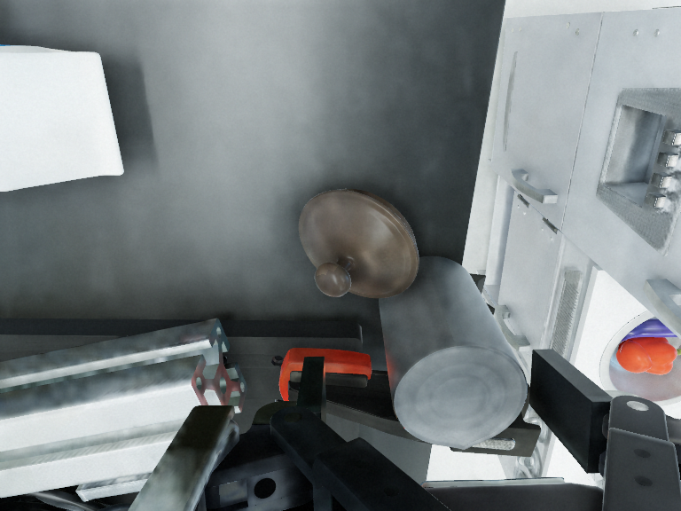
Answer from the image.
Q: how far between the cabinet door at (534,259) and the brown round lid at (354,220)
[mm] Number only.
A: 599
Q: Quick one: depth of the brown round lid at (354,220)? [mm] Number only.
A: 158
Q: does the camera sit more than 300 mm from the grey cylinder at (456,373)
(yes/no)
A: No
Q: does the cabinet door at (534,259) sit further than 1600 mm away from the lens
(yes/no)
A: No
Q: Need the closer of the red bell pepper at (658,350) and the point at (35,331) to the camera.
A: point at (35,331)
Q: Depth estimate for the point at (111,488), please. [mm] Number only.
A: 178
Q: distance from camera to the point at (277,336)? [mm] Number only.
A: 197
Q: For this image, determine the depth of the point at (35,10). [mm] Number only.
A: 152
